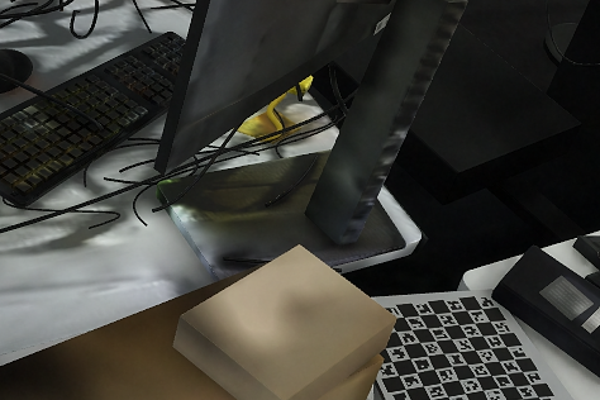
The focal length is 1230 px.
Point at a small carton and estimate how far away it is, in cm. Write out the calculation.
Position in the image: (265, 324)
Opposite edges: (243, 277), (328, 390)
Size in the image = √((328 − 243)² + (390 − 277)²) = 141 px
True size ≈ 13.7 cm
Distance from the camera = focal length × true size ÷ size in the image = 1230 × 13.7 ÷ 141 = 119.5 cm
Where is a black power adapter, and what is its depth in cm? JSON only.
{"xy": [536, 281], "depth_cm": 152.7}
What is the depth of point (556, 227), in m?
2.562
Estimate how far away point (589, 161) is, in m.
2.932
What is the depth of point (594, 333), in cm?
148.6
